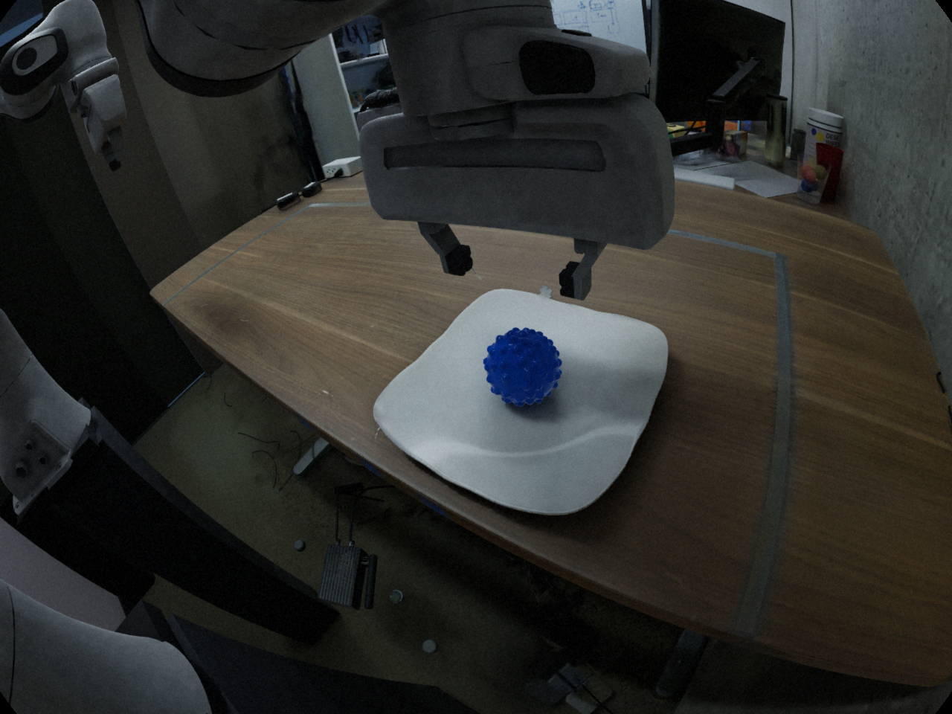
Can you tell whether the blue spiky ball is broader than 3 cm? (yes/no)
Yes.
how far away is the greenish cylindrical container at x=773, y=132 from the camera in this shot
Answer in cm.
~79.8 cm.
Of the blue spiky ball and the clear cup at x=807, y=174, which is a longer way from the camera?
The clear cup.
